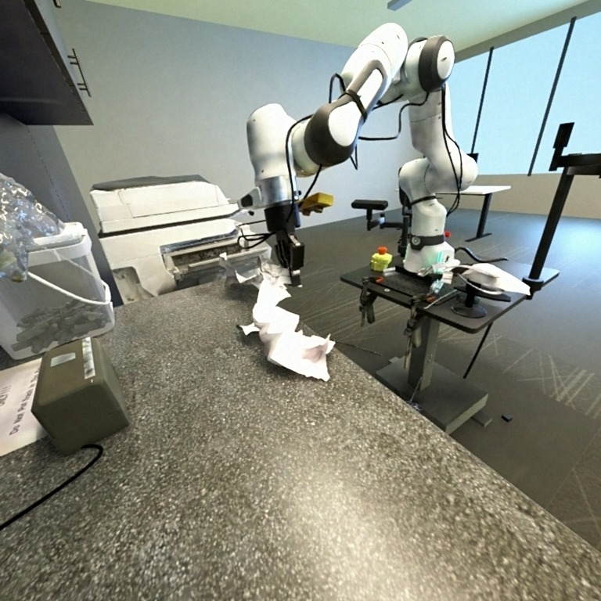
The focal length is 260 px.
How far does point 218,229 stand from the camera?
3.895 feet

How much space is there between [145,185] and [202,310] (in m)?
0.638

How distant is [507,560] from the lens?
239 mm

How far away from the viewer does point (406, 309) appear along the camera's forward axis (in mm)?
2338

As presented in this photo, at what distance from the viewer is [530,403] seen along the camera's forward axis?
1.375 m

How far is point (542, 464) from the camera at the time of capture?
110.9cm

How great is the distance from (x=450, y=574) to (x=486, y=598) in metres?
0.027

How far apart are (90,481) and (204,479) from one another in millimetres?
146

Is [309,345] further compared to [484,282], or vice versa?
[484,282]

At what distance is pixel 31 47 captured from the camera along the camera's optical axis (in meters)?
0.674

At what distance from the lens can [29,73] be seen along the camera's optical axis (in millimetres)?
827

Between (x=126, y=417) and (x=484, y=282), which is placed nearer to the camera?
(x=126, y=417)

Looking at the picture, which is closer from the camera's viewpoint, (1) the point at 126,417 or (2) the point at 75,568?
(2) the point at 75,568

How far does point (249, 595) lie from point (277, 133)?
636mm

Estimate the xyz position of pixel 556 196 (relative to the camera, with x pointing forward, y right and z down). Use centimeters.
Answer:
(77.5, 74.9, -30.6)

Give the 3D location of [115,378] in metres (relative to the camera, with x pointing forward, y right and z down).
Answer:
(0.451, -0.316, 0.133)

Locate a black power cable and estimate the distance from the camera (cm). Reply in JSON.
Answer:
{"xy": [99, 453], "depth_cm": 35.8}

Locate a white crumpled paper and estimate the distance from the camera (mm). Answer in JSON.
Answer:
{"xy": [275, 272], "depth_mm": 599}

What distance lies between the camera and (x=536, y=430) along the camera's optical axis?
124.4 centimetres
